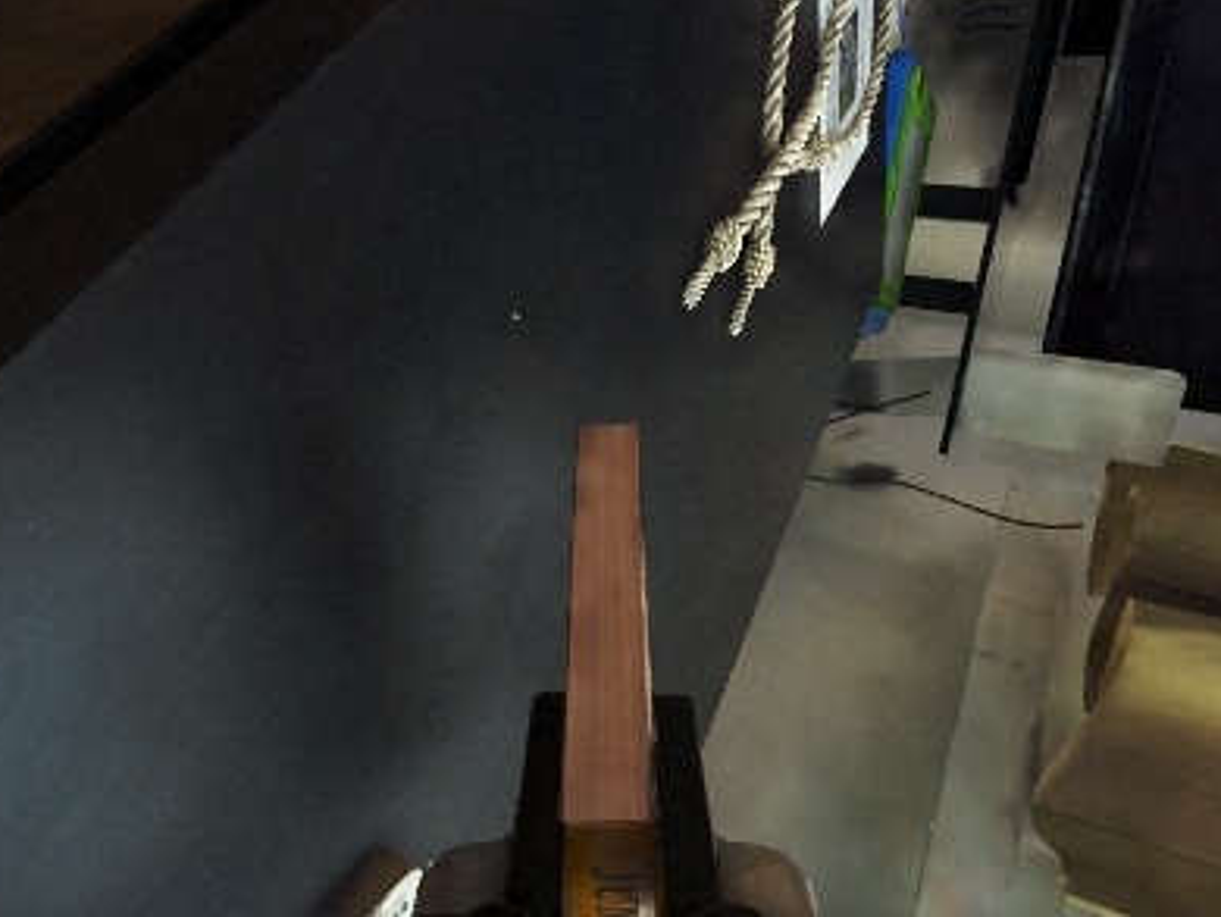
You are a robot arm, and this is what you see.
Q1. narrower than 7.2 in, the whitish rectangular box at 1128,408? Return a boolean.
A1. true

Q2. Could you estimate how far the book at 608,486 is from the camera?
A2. 6.8 in

